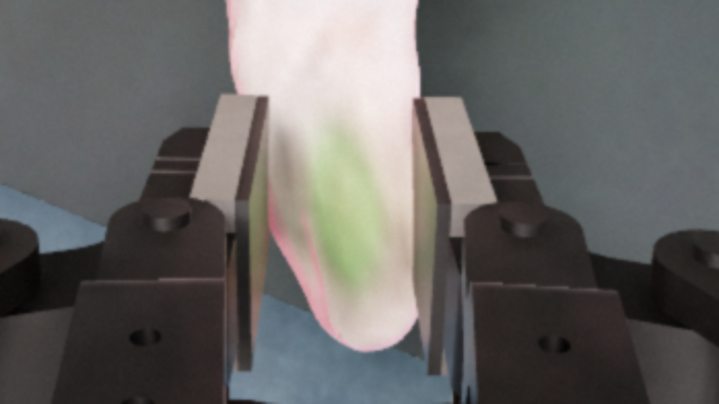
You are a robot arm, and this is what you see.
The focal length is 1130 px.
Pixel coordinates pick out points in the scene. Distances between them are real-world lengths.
the point at (287, 347) → the point at (478, 5) length: 7.0cm
the point at (178, 182) distance from lens: 13.6cm
the point at (192, 165) distance from lens: 14.1cm
depth margin the point at (141, 128) over the point at (23, 351): 9.1cm
sensor-to-point at (275, 378) distance: 20.7cm
distance camera to the point at (287, 347): 20.7cm
